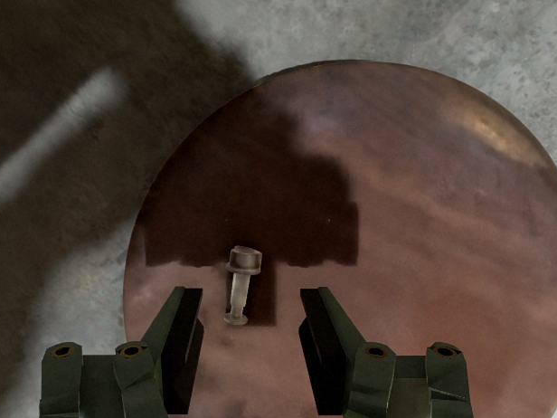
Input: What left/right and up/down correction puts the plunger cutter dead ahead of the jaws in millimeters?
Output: Left 5 mm / up 7 mm.
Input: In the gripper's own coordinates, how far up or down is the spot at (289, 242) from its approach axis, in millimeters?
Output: Up 10 mm.
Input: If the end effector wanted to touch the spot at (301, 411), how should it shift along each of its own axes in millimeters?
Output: Right 31 mm / down 91 mm / forward 46 mm.
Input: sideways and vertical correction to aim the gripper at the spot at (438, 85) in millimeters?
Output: Right 108 mm / up 99 mm.
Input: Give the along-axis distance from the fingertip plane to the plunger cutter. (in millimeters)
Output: 45 mm.
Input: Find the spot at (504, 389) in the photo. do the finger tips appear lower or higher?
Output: Higher.
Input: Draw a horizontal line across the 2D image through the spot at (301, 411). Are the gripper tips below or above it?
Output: Above.
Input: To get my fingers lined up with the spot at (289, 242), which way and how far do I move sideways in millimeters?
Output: Right 23 mm.
